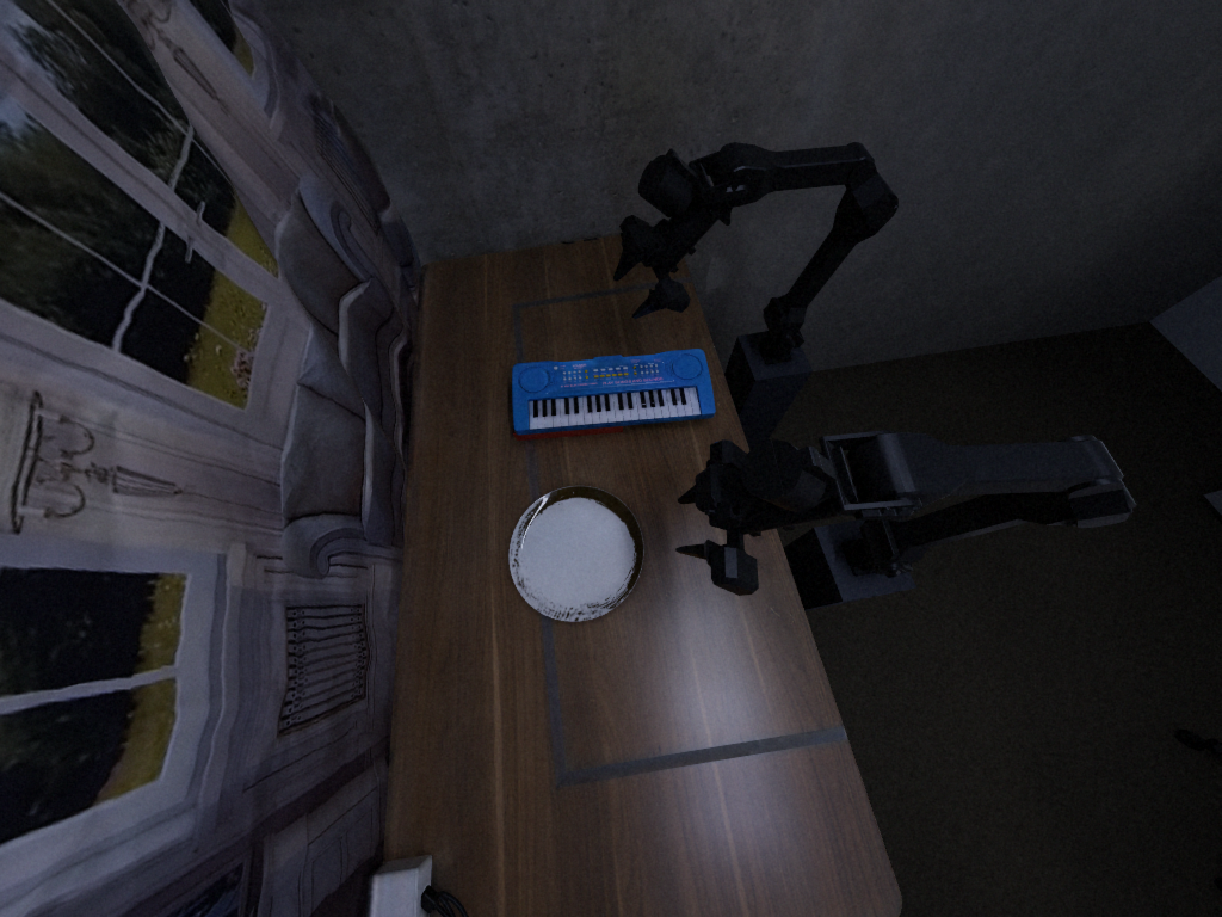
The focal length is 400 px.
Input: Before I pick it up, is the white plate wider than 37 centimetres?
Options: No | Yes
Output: No
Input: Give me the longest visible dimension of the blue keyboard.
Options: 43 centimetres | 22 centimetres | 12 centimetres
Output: 43 centimetres
